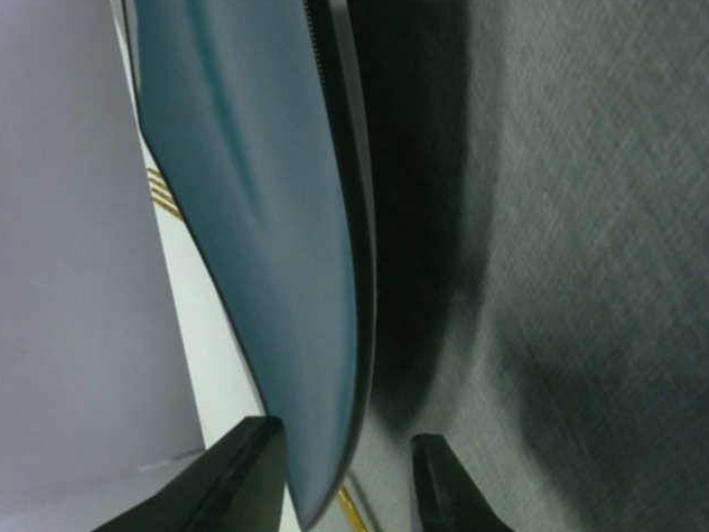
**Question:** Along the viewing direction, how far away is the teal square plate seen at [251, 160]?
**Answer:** 226 mm.

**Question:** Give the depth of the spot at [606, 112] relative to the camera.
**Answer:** 98 mm.

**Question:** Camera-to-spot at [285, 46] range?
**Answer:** 170 mm.

